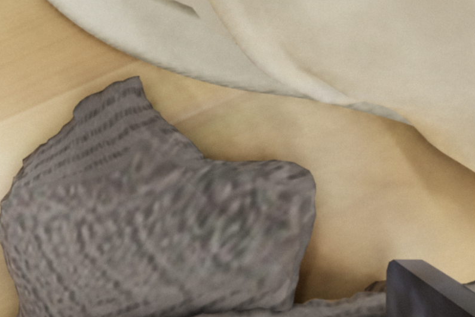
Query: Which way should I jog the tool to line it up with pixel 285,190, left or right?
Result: Right.
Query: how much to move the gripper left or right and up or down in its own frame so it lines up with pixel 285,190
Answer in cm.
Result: Right: 3.7cm, up: 1.5cm.
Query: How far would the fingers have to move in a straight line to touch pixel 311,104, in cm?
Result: 11.0cm.
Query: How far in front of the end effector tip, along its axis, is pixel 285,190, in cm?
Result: 5.9cm.
